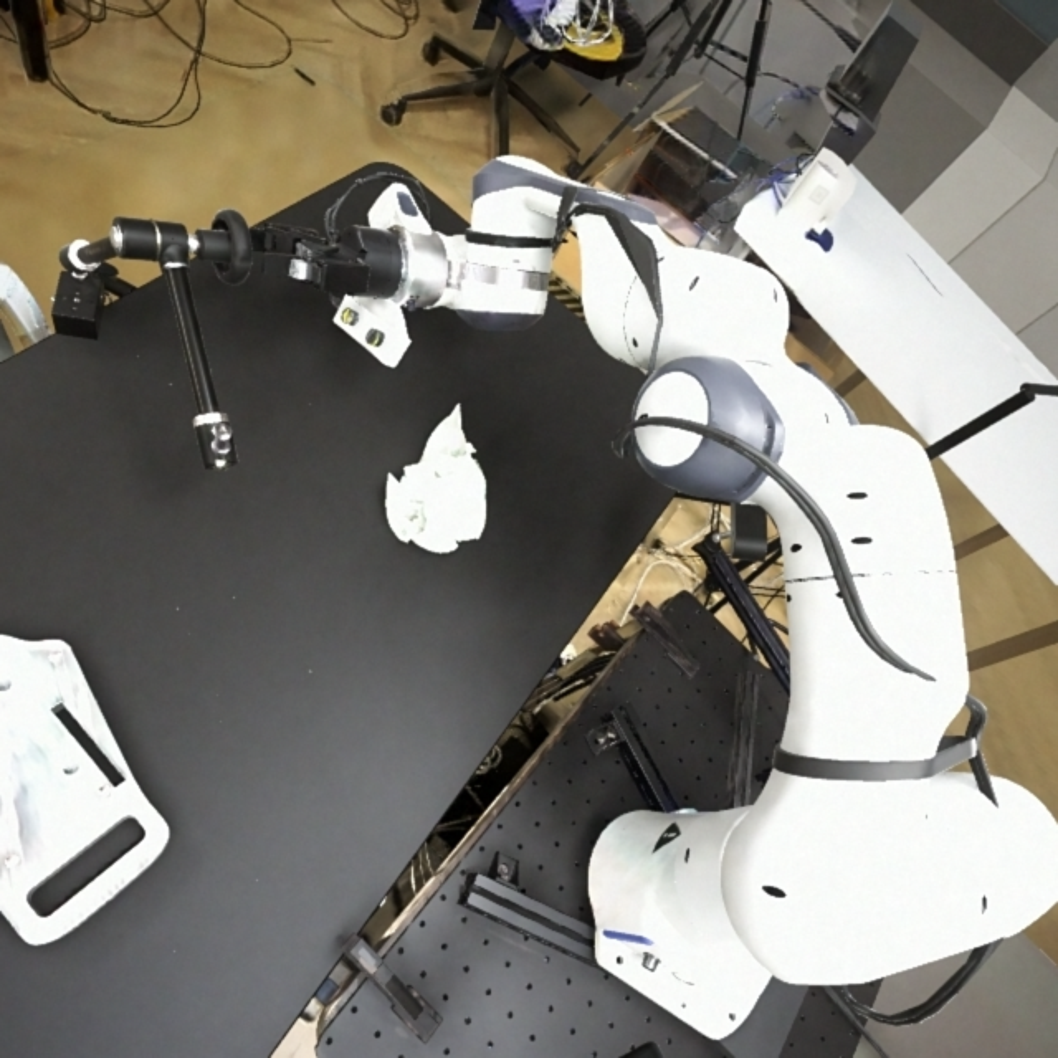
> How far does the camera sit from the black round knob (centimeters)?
78.7 centimetres
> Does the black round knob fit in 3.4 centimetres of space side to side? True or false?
false
